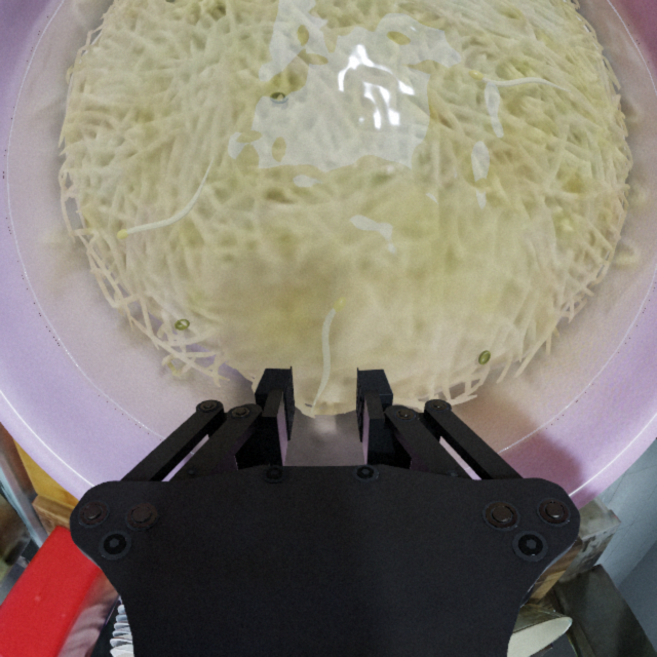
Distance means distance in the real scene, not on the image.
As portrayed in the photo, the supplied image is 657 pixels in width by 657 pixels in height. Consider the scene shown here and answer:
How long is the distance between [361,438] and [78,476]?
0.322 ft

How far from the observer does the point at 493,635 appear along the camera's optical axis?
0.03 meters

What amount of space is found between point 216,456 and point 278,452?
2.2cm

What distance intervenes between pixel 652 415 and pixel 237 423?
147mm

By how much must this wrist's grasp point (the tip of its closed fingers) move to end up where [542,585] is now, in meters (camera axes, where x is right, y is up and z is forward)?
(0.263, -0.295, 0.151)

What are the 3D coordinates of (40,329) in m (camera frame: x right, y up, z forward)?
(-0.116, 0.000, 0.100)

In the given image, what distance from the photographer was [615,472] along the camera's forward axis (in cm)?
8.8

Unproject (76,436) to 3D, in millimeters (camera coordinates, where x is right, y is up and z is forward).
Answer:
(-91, -39, 93)

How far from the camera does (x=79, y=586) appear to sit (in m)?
0.18

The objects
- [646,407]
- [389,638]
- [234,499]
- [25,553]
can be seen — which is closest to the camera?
[389,638]

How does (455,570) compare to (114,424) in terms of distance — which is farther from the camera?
(114,424)

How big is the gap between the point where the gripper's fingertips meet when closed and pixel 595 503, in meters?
0.47

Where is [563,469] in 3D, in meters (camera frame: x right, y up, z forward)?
(0.090, -0.054, 0.099)

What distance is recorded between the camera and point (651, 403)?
0.09 meters

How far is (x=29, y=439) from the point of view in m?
0.08

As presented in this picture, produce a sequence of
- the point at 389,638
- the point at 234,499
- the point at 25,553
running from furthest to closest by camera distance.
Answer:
1. the point at 25,553
2. the point at 234,499
3. the point at 389,638

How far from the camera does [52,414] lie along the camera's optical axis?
0.09m

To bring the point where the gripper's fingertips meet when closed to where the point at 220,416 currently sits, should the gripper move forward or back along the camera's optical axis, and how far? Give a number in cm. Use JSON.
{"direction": "back", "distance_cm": 3.2}

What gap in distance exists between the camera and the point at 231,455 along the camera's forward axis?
6.8cm

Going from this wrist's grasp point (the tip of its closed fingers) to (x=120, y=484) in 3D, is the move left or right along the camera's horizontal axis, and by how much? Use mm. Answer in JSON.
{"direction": "left", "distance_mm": 38}

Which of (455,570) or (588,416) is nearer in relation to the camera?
(455,570)

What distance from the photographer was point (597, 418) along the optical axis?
103 mm

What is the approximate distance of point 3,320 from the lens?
0.279ft

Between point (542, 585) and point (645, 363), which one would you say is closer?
point (645, 363)

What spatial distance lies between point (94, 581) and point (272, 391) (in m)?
0.32

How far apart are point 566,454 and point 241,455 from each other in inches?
4.71

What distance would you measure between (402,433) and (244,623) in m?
0.05
